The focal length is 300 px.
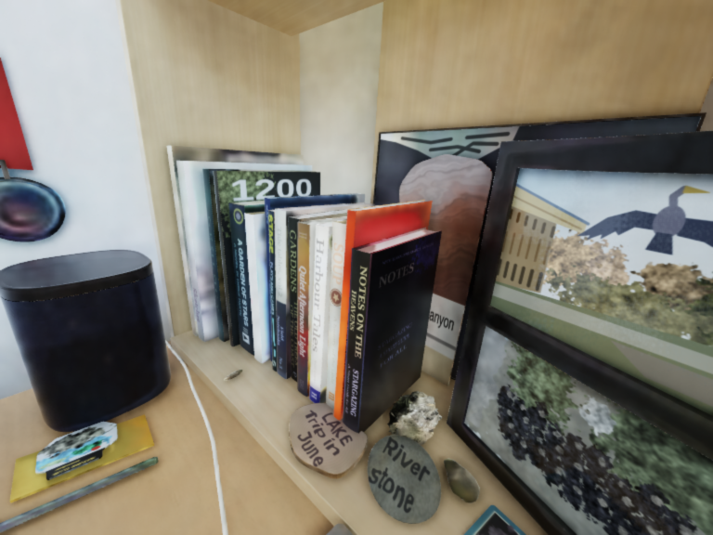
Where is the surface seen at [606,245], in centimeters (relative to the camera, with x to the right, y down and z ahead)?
(15.1, -1.3, 18.3)

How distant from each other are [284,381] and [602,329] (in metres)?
0.324

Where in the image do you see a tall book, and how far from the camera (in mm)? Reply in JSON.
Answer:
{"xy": [190, 188], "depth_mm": 383}

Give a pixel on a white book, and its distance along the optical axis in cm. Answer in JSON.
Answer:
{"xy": [255, 267], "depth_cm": 36.3}

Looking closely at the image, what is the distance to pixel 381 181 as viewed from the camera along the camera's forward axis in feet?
1.381

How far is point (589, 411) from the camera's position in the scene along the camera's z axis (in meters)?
0.199

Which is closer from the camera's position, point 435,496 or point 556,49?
point 435,496

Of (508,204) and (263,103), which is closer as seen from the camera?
(508,204)

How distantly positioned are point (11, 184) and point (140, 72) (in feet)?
0.709

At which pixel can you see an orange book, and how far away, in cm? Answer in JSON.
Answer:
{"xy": [363, 219], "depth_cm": 25.5}

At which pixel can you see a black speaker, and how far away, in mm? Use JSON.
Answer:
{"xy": [63, 319], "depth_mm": 279}

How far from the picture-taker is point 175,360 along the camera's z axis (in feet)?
1.418

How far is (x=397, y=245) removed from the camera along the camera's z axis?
10.60 inches

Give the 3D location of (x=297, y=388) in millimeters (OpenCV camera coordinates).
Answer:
(-71, 145, 362)

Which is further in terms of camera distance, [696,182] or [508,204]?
[508,204]

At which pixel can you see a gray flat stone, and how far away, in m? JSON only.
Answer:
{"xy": [401, 461], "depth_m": 0.265}

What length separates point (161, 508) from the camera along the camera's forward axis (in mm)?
249

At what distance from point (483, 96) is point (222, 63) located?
0.350 metres

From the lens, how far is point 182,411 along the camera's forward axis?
13.60 inches

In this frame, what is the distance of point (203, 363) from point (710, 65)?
1.853ft

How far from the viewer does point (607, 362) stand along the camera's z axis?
187 mm

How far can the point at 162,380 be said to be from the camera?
36.7 cm
